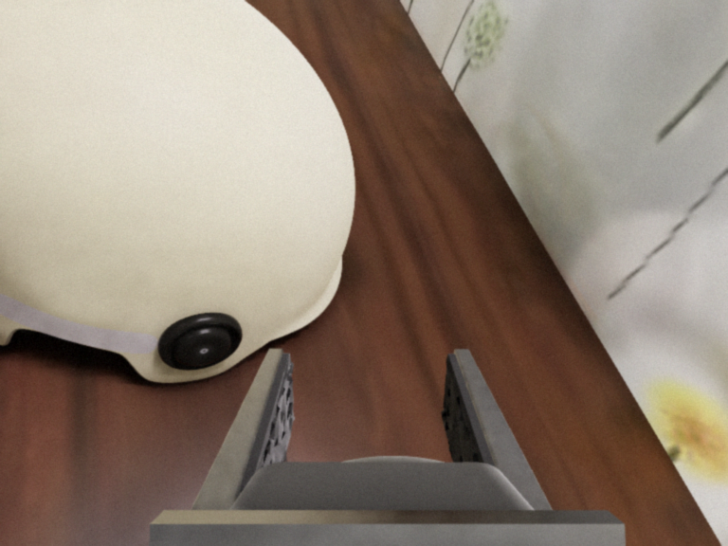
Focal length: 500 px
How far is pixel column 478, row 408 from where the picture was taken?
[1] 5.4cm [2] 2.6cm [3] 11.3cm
3
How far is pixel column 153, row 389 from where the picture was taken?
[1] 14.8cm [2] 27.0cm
2
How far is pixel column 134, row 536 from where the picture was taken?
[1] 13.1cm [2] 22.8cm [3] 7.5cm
2
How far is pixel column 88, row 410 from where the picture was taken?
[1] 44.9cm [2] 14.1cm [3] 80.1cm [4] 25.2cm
4
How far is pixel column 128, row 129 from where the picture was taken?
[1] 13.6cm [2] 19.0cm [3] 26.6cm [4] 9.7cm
2
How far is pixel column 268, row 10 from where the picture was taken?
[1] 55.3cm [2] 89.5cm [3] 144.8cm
1
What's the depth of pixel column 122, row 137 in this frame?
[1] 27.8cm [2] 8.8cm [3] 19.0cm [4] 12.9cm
3
